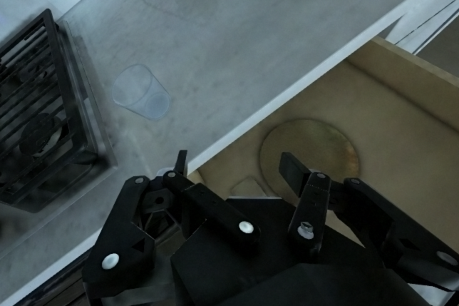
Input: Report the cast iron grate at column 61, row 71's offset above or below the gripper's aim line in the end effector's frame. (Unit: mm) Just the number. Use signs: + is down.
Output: -74
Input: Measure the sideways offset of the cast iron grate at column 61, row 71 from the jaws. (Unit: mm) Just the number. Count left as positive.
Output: +303
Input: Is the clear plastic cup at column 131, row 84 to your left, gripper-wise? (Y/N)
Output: Y
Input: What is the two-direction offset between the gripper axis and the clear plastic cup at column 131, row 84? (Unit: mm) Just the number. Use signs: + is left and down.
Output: [+142, -55]
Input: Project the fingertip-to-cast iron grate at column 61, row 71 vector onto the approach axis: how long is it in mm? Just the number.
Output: 212
